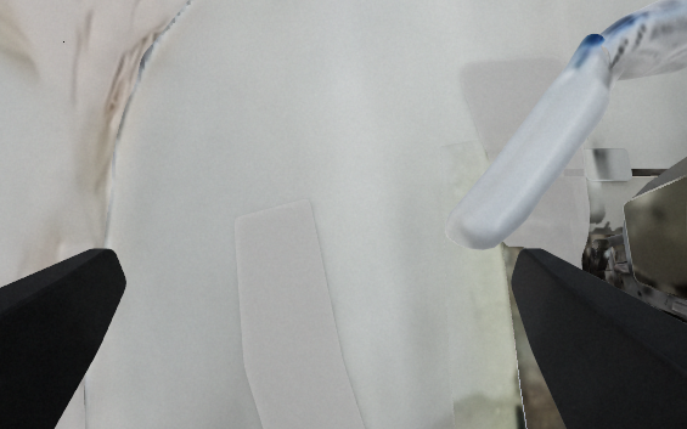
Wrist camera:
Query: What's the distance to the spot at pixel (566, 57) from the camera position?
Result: approx. 33.6 centimeters
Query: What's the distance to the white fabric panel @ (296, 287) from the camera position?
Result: approx. 28.6 centimeters
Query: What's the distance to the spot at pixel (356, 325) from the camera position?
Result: approx. 28.1 centimeters
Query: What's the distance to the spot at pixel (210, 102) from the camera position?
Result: approx. 32.9 centimeters
